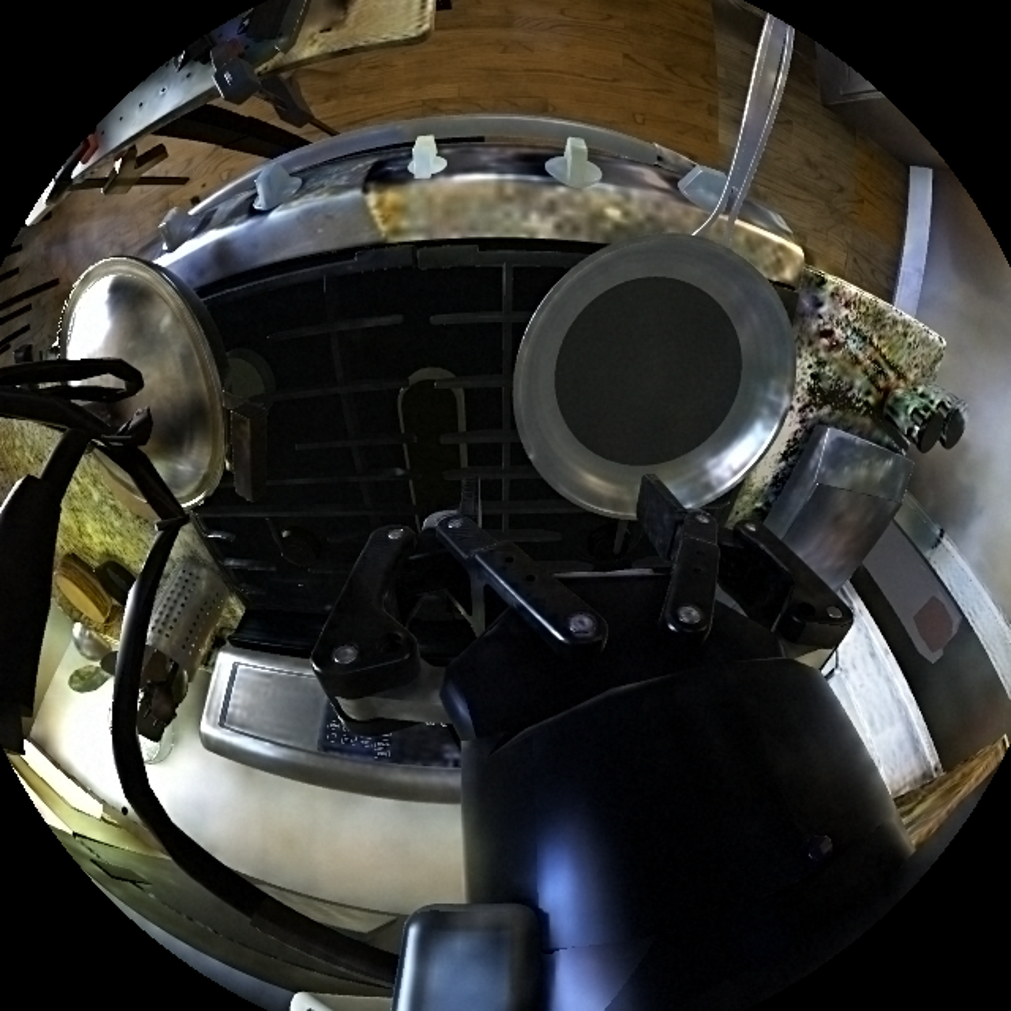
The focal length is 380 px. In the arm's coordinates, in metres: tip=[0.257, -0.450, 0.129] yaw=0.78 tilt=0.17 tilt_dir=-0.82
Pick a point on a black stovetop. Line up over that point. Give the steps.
Black stovetop: pixel (330, 272)
Where the gripper would land: (529, 370)
Offset right in the image ≈ -0.167 m
Offset up in the image ≈ 0.090 m
Image right, in the arm's axes = (cos(yaw), sin(yaw)) = (cos(0.78), sin(0.78)) = (0.711, 0.703)
Image up, in the arm's axes = (-sin(yaw), cos(yaw)) = (-0.703, 0.711)
Move = offset right × image right + offset up × image up = -0.167 × (0.711, 0.703) + 0.090 × (-0.703, 0.711) = (-0.182, -0.053) m
Target = tip + move = (0.257, -0.450) + (-0.182, -0.053) = (0.075, -0.503) m
Length of the move = √((-0.182)² + (-0.053)²) = 0.190 m
Lined up before the move (within 0.02 m)? 0.190 ≥ 0.02, so no
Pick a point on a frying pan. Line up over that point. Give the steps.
Frying pan: pixel (637, 348)
Where the gripper would land: (529, 370)
Offset right in the image ≈ 0.095 m
Offset up in the image ≈ 0.020 m
Image right, in the arm's axes = (cos(yaw), sin(yaw)) = (cos(0.78), sin(0.78)) = (0.711, 0.703)
Image up, in the arm's axes = (-sin(yaw), cos(yaw)) = (-0.703, 0.711)
Move = offset right × image right + offset up × image up = 0.095 × (0.711, 0.703) + 0.020 × (-0.703, 0.711) = (0.053, 0.081) m
Target = tip + move = (0.257, -0.450) + (0.053, 0.081) = (0.310, -0.369) m
Length of the move = √(0.053² + 0.081²) = 0.097 m
Lined up before the move (within 0.02 m)? 0.097 ≥ 0.02, so no
